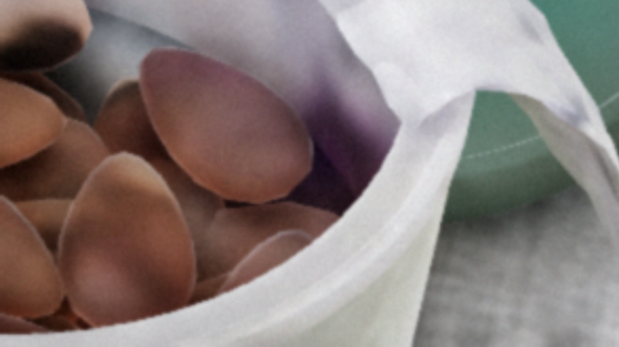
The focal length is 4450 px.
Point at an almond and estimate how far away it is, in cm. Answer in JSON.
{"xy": [260, 156], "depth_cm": 40.5}
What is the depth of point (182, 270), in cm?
39.4
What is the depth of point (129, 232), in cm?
39.4
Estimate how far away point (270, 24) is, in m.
0.418
